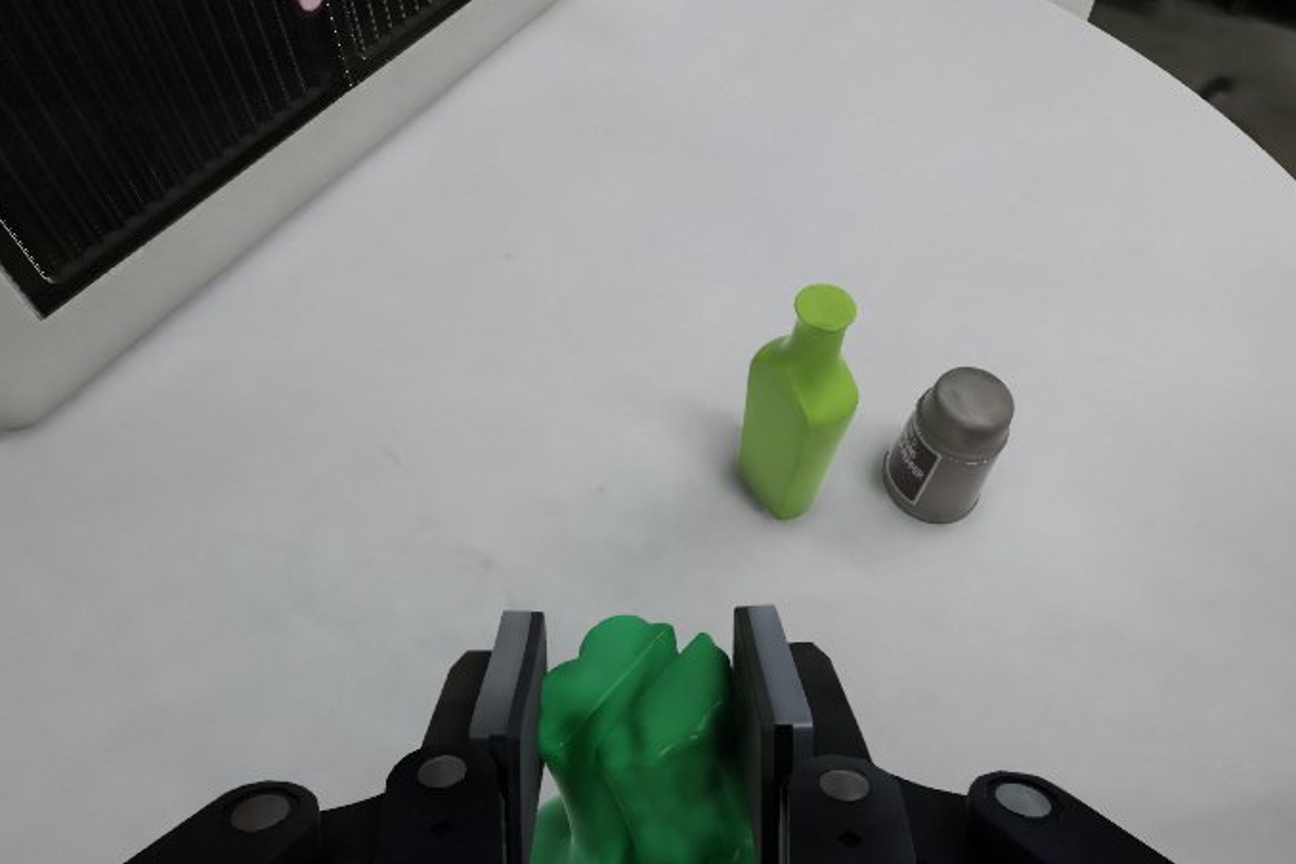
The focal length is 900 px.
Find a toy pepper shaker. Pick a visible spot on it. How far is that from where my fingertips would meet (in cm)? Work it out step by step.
Where the fingertips would meet: pixel (643, 654), depth: about 14.6 cm
Toy pepper shaker: pixel (918, 480), depth: about 37.8 cm
Ahead = object depth - fingertip depth = 37.8 - 14.6 = 23.2 cm
Right of the fingertips: about 11.4 cm
Down from the fingertips: about 1.6 cm
Total distance = sqrt(ahead^2 + right^2 + down^2) = sqrt(23.2^2 + 11.4^2 + 1.6^2) = 25.9 cm
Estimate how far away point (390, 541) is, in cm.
38.2
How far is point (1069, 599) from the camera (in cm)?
37.4
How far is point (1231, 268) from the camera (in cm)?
49.6
